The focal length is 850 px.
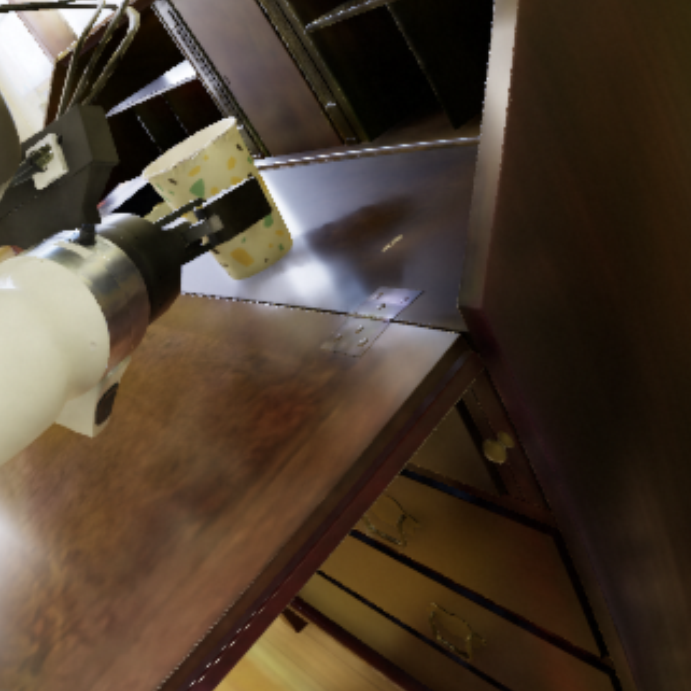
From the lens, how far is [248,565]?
0.39 metres

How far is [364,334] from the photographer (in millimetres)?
488

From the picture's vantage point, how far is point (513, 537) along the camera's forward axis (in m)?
0.53

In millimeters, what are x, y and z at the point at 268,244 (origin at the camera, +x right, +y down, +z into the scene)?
(-59, -79, 656)

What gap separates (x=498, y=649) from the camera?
0.70 metres

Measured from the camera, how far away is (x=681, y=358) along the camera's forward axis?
1.664ft

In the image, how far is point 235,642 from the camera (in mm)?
370

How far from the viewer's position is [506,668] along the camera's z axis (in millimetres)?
720

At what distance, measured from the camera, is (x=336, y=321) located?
1.709ft

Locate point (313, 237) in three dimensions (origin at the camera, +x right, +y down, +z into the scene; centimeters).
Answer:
(-2.5, -8.6, 67.5)

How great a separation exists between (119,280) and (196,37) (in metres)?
0.55

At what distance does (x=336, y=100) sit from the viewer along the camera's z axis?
81.2 centimetres

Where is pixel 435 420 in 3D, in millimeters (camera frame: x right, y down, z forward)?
(45, 37, 419)
